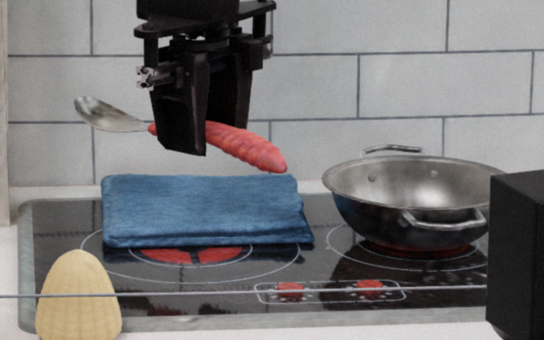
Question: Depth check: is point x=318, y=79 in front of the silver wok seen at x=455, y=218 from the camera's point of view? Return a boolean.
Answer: False

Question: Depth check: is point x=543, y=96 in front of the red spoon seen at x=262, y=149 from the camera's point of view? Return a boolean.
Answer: False

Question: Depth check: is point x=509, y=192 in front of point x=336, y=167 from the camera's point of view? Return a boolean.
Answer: True

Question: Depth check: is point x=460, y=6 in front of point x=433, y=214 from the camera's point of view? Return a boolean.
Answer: False

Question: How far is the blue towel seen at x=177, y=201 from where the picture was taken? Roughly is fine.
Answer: 0.96 m.

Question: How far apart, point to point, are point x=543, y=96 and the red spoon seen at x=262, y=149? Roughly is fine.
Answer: 0.23 m.

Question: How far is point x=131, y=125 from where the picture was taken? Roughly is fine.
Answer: 0.96 m.

